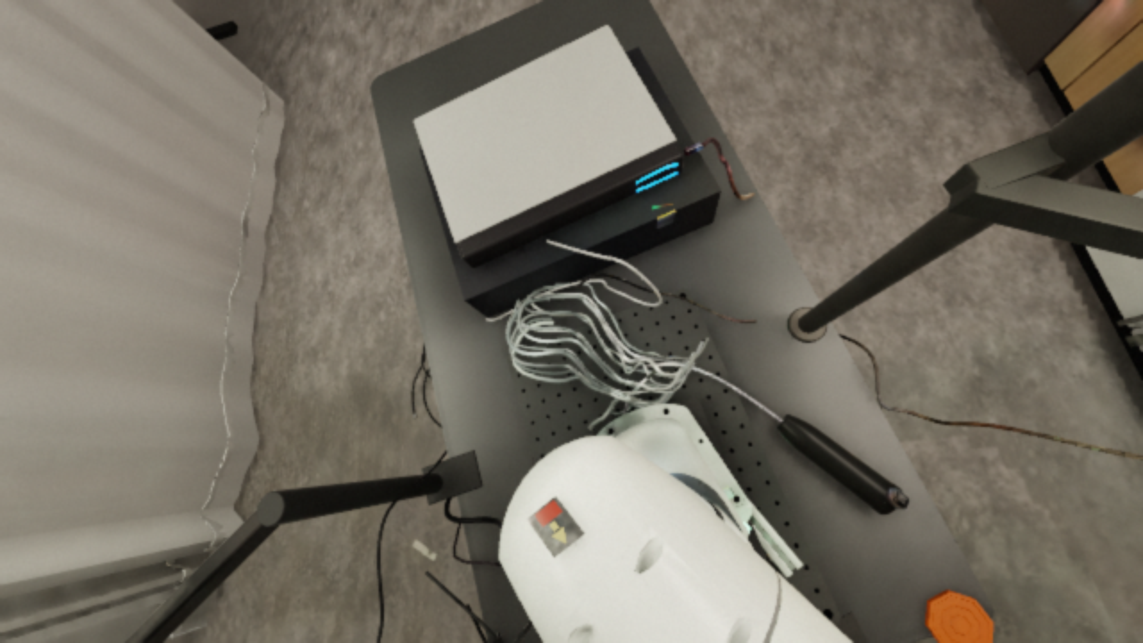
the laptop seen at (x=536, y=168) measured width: 34cm
